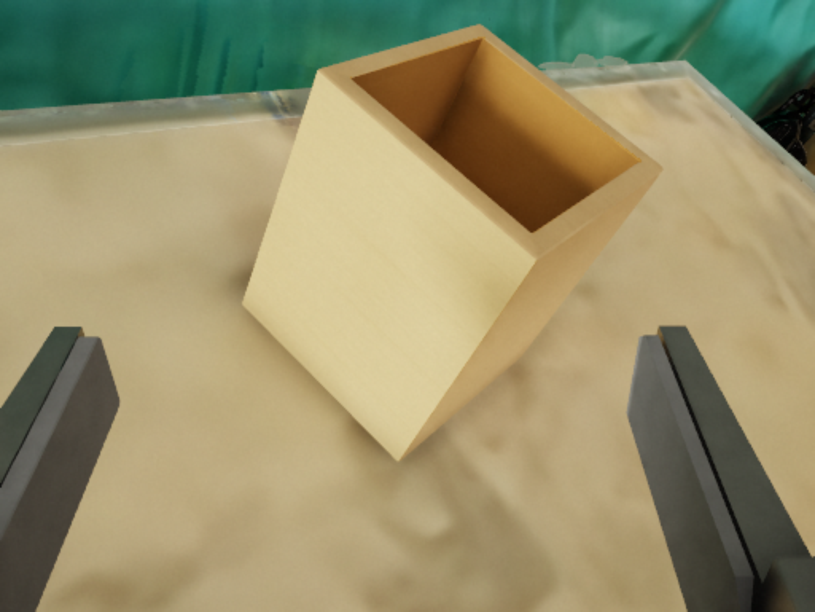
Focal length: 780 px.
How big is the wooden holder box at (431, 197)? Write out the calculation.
True size: about 12.5 cm
Edge pixels: (301, 364), (534, 66)
Size in pixels = sqrt((534 - 301)^2 + (364 - 66)^2) = 378 px
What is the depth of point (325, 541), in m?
0.233
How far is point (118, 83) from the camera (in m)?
0.415
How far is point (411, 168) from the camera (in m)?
0.205
